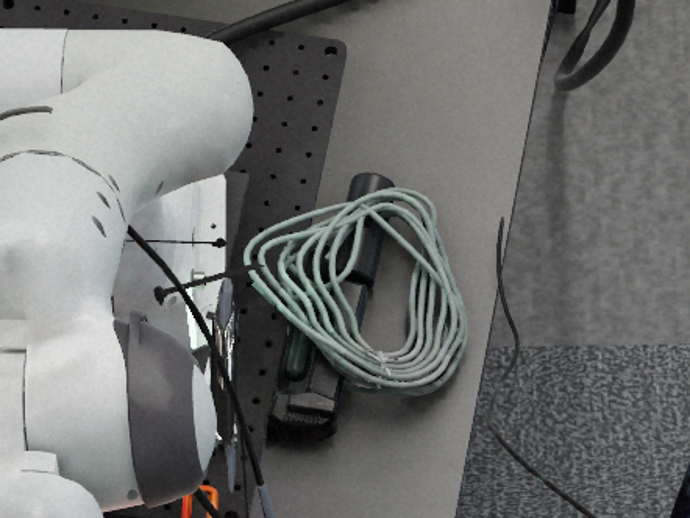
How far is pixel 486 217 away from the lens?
103.07 inches

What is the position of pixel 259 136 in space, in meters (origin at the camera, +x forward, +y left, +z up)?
(2.642, 0.071, 0.102)

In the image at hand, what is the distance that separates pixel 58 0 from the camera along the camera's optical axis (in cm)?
270.6

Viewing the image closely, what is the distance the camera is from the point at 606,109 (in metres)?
3.520

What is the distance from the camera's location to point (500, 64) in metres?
2.686

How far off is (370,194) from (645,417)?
2.830 feet

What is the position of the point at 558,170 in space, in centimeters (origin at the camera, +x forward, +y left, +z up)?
(348.6, -23.3, 9.7)

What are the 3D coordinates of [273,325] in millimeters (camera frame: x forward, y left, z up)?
(2560, 57, -53)

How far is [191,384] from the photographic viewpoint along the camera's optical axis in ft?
6.412

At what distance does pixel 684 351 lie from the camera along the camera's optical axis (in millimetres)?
3380

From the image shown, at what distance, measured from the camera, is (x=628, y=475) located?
10.878 feet

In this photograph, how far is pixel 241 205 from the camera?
2575 mm

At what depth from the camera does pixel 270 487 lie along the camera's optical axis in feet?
8.229
